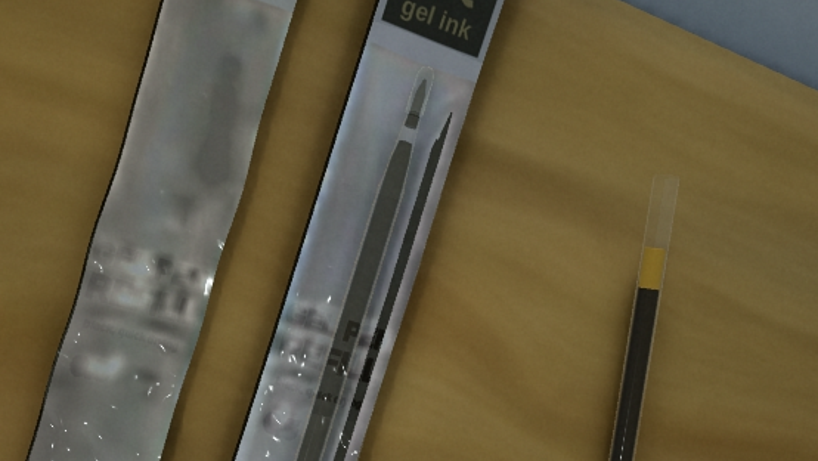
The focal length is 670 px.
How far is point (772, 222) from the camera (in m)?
0.165
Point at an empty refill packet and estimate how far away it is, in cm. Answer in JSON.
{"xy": [197, 107], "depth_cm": 13.6}
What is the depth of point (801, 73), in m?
0.162
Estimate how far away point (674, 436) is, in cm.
16.4
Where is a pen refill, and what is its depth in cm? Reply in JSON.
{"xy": [625, 417], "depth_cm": 15.7}
